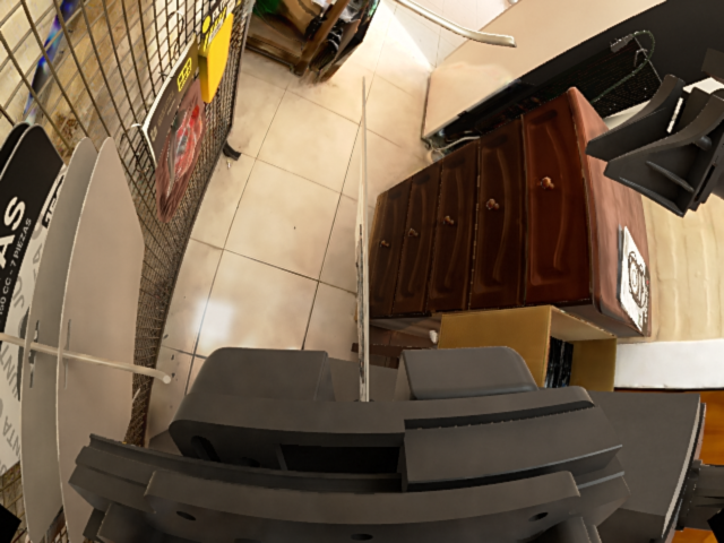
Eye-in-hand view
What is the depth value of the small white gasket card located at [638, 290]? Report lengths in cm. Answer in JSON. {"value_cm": 56.7}
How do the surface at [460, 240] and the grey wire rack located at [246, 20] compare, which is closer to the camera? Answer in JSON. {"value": "grey wire rack located at [246, 20]"}
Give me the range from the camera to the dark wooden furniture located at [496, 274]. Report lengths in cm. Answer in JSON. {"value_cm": 69.5}
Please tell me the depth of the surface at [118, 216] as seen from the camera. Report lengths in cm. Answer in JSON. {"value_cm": 20.9}
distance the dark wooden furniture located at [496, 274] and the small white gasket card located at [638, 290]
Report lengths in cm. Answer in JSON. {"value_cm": 32.6}
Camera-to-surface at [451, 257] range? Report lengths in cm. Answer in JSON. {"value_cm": 83.6}
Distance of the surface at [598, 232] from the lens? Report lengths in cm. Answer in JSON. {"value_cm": 50.2}
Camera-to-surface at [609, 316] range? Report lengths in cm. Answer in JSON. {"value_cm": 48.6}
